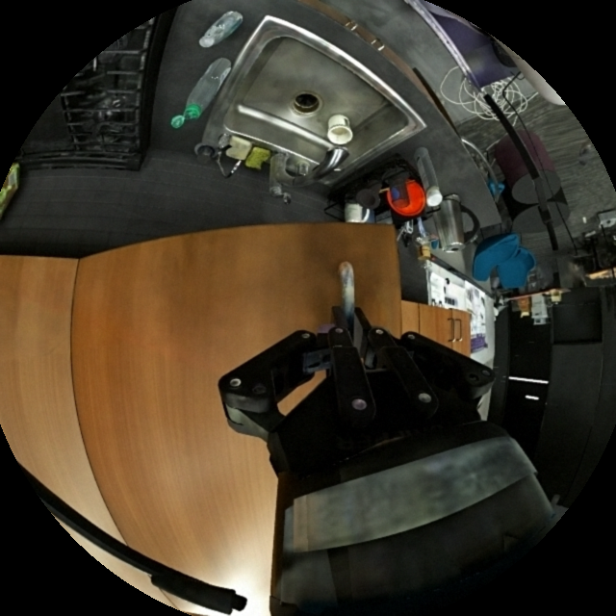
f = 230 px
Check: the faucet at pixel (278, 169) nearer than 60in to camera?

Yes

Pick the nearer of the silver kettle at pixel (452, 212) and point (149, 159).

Point (149, 159)

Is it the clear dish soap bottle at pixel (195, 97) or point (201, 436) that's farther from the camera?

The clear dish soap bottle at pixel (195, 97)

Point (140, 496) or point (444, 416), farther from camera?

Point (140, 496)

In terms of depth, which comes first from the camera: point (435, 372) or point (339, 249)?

Point (435, 372)

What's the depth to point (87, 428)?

7.7in

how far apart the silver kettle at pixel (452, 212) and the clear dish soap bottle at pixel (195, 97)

40.0in

